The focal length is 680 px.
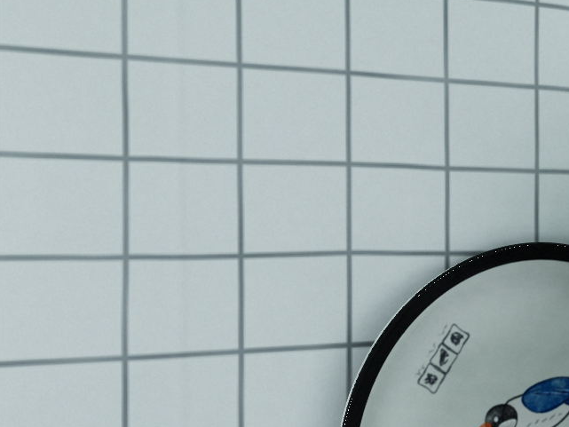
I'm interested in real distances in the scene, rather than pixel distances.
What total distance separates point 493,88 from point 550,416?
0.155 metres

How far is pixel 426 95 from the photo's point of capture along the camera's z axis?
306 mm

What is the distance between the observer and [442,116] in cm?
30.7

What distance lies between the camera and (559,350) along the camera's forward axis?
308 mm

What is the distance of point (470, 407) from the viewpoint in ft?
0.972

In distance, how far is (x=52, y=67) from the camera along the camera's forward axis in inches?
10.64

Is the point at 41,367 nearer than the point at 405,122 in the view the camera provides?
Yes

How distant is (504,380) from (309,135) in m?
0.141

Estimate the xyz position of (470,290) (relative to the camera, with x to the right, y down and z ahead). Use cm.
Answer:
(8.2, 3.4, 29.4)

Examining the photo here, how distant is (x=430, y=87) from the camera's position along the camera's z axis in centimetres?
30.6

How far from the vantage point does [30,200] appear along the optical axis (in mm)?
266

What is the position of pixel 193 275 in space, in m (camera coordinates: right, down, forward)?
(-0.036, 0.025, 0.278)

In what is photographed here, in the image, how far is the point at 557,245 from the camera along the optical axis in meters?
0.293

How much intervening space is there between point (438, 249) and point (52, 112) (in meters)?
0.169

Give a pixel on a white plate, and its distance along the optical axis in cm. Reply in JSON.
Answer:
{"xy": [524, 385], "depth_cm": 30.3}

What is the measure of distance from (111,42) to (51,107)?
34mm

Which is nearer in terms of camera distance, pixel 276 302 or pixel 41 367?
pixel 41 367
